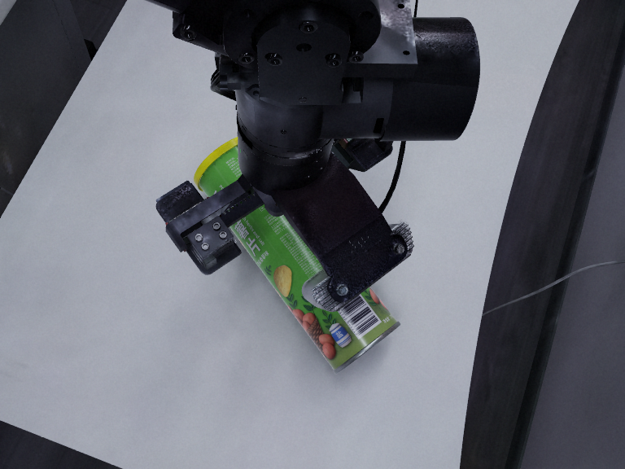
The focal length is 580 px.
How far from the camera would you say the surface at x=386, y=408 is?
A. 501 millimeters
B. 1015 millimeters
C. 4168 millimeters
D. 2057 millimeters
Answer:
A
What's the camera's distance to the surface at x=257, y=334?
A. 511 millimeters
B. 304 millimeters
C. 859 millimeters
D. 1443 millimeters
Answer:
A
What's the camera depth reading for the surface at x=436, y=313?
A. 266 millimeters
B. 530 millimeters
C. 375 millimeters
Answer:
B
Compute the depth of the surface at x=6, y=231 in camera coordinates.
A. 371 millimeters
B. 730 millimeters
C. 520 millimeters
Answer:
C
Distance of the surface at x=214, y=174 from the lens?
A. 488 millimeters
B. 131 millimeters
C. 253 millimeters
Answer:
A
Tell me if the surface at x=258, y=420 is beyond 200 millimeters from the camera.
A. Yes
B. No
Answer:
A
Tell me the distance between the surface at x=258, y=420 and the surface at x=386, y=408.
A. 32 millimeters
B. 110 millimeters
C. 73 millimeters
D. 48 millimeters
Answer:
B
